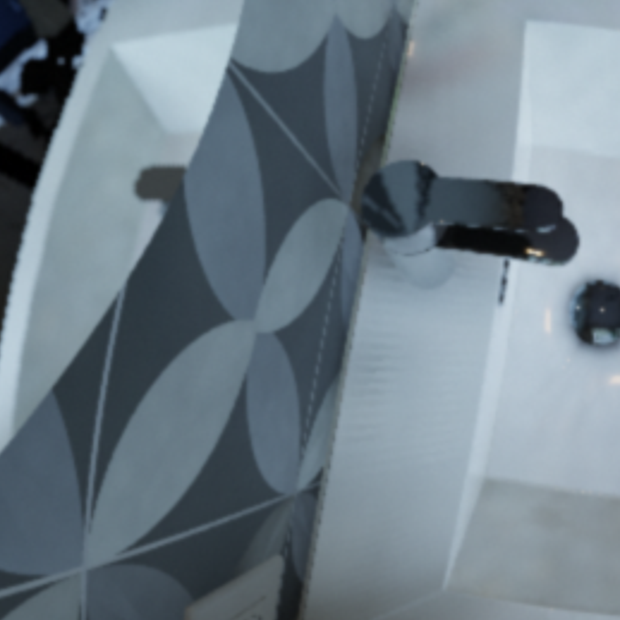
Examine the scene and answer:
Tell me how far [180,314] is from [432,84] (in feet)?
1.220

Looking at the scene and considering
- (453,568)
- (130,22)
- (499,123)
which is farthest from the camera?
(499,123)

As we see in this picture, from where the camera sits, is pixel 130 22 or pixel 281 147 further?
pixel 281 147

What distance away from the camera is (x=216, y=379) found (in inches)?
10.40

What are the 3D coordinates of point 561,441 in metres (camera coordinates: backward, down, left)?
(-0.483, 0.136, -0.256)

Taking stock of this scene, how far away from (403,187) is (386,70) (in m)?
0.203

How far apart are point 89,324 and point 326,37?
0.837 ft

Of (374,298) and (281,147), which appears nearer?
(281,147)

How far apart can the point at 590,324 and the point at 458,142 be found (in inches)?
8.99

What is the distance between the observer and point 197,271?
0.778 feet

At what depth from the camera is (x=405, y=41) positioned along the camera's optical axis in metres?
0.488

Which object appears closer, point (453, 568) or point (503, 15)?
point (453, 568)

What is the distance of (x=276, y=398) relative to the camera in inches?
13.16

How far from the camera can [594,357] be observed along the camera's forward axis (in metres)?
0.489

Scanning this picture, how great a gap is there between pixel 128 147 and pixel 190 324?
0.094 m

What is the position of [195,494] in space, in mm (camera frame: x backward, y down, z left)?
(-255, 93, 61)

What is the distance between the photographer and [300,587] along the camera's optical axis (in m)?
0.420

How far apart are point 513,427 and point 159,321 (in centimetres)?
41.4

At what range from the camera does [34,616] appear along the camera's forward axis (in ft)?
0.502

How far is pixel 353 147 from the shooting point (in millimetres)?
398

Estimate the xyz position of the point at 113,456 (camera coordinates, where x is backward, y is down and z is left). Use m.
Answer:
(-0.196, 0.057, 0.080)

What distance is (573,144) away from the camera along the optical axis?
524 mm

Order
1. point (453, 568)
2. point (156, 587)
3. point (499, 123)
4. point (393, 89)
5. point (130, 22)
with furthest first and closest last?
point (393, 89)
point (499, 123)
point (453, 568)
point (156, 587)
point (130, 22)
